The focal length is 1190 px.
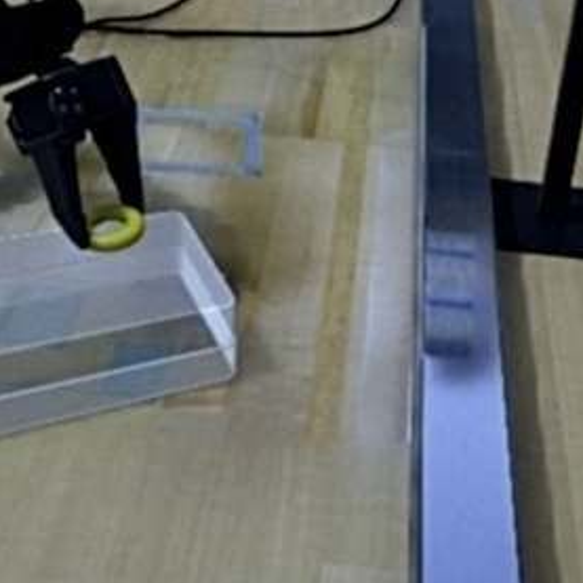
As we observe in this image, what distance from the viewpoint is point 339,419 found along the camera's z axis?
0.70m

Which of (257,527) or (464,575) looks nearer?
(464,575)

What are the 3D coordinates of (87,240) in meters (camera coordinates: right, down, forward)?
(-0.116, -0.030, 0.701)

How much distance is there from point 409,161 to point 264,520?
40.7 cm

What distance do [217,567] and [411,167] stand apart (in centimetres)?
43.3

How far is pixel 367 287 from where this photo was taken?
0.81 m

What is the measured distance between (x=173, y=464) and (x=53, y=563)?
0.09 meters

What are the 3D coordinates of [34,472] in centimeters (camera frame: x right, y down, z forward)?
(-13.5, 9.5, 66.5)

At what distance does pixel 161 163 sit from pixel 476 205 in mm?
265

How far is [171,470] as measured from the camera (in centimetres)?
66.8

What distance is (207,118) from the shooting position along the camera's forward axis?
1.00 meters

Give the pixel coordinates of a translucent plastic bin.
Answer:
(114, 318)

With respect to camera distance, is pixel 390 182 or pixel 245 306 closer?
pixel 245 306

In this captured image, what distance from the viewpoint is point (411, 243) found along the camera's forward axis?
86.1 centimetres

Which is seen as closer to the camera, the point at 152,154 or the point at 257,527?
the point at 257,527

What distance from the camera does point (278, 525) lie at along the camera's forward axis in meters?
0.64

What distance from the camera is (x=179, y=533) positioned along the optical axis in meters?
0.63

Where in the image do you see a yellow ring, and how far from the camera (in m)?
(127,238), 0.706 m

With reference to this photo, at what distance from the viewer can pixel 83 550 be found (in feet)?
2.04
